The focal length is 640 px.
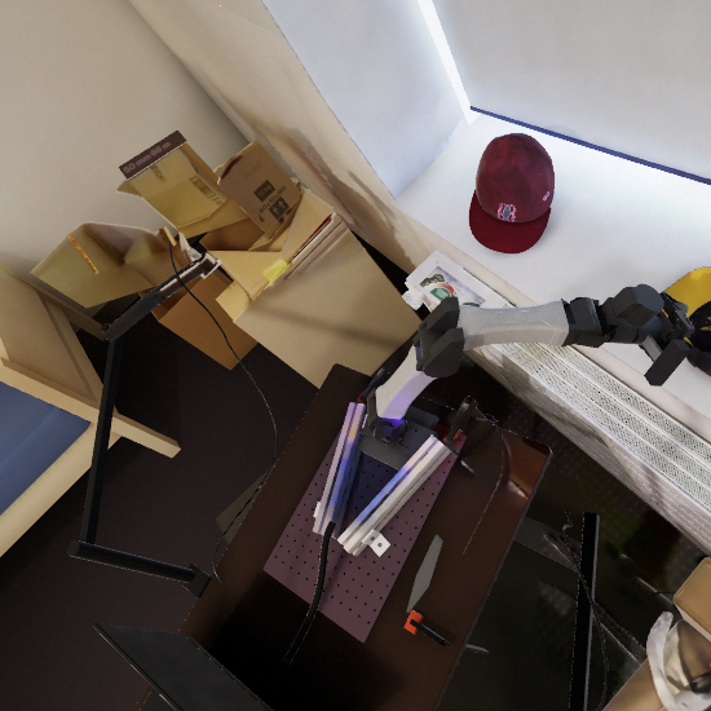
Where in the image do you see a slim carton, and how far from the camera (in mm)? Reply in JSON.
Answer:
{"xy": [360, 314], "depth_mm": 2274}

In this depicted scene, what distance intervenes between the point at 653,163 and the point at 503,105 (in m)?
0.425

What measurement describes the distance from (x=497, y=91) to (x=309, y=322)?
958 mm

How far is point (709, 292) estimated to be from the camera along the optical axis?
1.208 meters

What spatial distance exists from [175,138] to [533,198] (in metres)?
1.372

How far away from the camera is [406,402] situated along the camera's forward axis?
4.134ft

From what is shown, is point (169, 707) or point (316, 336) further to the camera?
point (316, 336)

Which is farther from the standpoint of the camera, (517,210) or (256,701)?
(517,210)

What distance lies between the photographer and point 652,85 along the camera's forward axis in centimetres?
115.6

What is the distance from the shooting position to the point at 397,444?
1.407m

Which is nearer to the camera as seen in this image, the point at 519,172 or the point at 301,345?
the point at 519,172

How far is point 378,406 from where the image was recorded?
1293mm

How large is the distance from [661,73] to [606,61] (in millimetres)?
117

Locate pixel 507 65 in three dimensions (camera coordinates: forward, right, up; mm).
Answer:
(1435, 353, 677)

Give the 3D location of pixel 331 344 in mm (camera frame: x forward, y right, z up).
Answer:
(2277, -81, 43)

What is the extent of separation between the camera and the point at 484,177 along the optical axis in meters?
1.399

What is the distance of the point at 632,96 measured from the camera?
47.95 inches

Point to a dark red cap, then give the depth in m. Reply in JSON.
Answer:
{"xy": [519, 219], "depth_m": 1.449}

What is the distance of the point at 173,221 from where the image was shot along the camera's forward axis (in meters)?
2.391
